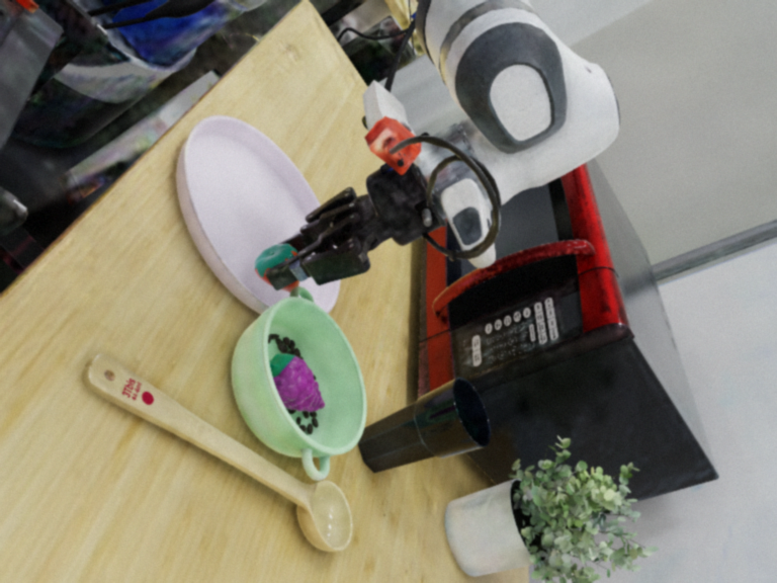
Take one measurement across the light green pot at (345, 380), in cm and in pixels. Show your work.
Actual span: about 15.1 cm
Edges: (249, 326), (354, 446)
Span in pixels = sqrt((354 - 249)^2 + (446 - 326)^2) = 159 px
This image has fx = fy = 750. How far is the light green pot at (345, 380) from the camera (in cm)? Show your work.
Distance = focal length * actual span / span in pixels = 750 * 15.1 / 159 = 71.2 cm
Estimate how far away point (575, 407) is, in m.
0.921
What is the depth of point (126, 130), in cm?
205.4
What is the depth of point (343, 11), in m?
2.321
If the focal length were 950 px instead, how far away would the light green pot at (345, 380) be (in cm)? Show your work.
Distance = focal length * actual span / span in pixels = 950 * 15.1 / 159 = 90.2 cm
